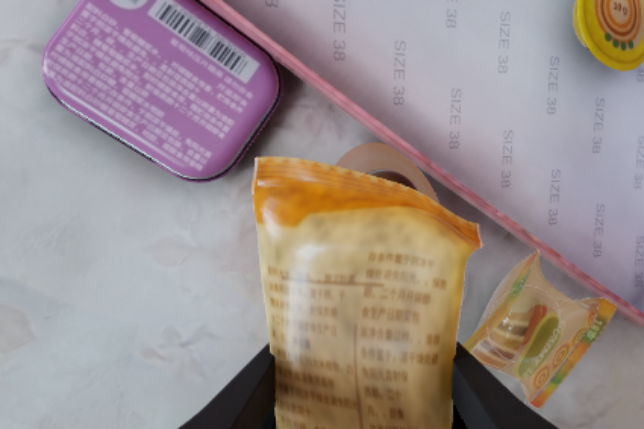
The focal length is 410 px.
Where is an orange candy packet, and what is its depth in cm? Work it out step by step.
Pixel: (518, 337)
Edges: (494, 291), (580, 360)
Apparent size = √((580 − 494)² + (360 − 291)²) = 110 px
Physical size ≈ 4.3 cm
Distance from the camera = focal length × physical size / apparent size = 410 × 4.3 / 110 = 16.0 cm
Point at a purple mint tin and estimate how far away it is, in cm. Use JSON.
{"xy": [211, 94], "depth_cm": 12.4}
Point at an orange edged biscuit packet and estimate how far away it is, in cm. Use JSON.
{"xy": [372, 238], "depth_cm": 8.8}
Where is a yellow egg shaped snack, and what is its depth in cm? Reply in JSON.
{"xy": [606, 18], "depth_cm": 15.2}
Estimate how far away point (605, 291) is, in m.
0.14
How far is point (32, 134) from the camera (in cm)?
12.7
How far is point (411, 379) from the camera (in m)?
0.09
